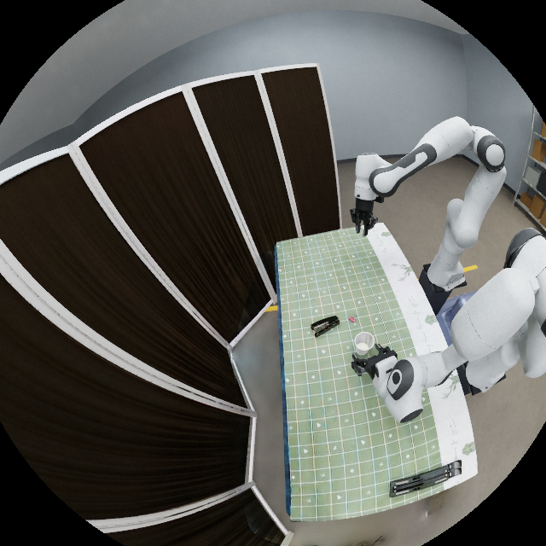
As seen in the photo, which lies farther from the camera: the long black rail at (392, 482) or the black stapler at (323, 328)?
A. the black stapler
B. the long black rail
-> A
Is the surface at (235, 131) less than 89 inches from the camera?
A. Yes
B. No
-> A
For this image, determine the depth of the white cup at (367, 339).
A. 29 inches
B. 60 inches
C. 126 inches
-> A
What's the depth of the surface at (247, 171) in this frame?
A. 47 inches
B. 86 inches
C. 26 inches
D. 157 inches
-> A
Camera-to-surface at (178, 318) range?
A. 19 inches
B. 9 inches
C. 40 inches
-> C
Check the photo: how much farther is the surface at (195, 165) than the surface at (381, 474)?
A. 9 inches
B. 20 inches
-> B
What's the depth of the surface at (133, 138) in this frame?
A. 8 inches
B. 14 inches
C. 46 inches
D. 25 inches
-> D
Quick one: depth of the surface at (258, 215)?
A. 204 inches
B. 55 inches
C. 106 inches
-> B
